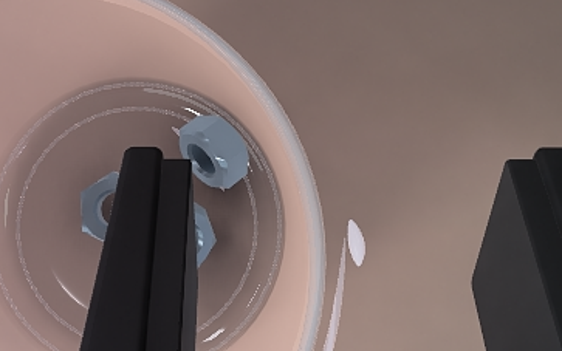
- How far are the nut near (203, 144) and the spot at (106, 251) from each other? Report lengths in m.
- 0.148 meters
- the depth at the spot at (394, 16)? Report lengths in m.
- 0.258 meters
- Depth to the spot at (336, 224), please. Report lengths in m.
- 0.256 meters
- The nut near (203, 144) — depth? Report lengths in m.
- 0.234 meters
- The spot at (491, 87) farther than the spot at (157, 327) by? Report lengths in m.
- 0.177 meters
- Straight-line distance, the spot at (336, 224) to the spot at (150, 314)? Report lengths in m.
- 0.176 meters
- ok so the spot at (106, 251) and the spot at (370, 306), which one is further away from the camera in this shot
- The spot at (370, 306)
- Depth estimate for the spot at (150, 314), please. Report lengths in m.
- 0.083 meters
